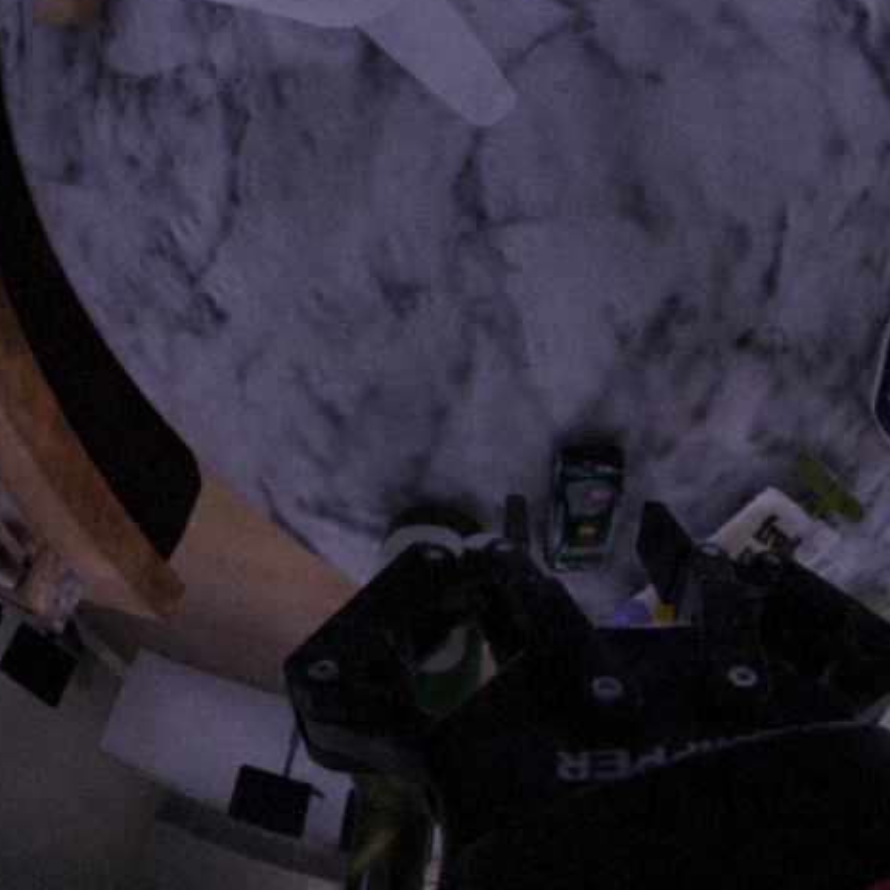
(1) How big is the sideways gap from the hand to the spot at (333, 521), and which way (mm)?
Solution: It comes to 108 millimetres left.
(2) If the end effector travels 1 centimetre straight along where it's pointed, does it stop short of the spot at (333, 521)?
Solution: yes
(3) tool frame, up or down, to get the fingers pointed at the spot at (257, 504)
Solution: Move down.
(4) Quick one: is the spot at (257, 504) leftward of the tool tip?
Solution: yes
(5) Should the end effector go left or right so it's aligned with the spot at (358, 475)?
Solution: Should be left.
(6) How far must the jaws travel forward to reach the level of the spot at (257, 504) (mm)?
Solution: Looks like 30 millimetres.
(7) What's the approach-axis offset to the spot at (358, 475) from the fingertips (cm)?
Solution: Around 1.9 centimetres to go.
